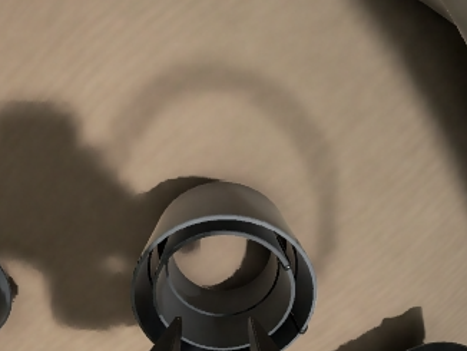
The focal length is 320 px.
Question: How deep is the spot at [108, 146] relative to the fingertips, in the gripper's pointing direction? Answer in centimetres. Roughly is fine. Digits only.
Answer: 9

Question: How deep is the spot at [128, 119] relative to the fingertips, in the gripper's pointing direction? Answer in centimetres. Roughly is fine. Digits only.
Answer: 9

Question: How deep is the spot at [278, 188] relative to the fingertips, in the gripper's pointing direction? Answer in centimetres. Roughly is fine. Digits only.
Answer: 9

Question: Does the ray from the fingers go within 2.8cm of the spot at [278, 188]?
Answer: no

Question: For the gripper to line up with the spot at [128, 119], what vertical move in the gripper frame is needed? Answer in centimetres. Roughly is fine. Digits only. Count up as positive.
Answer: 8

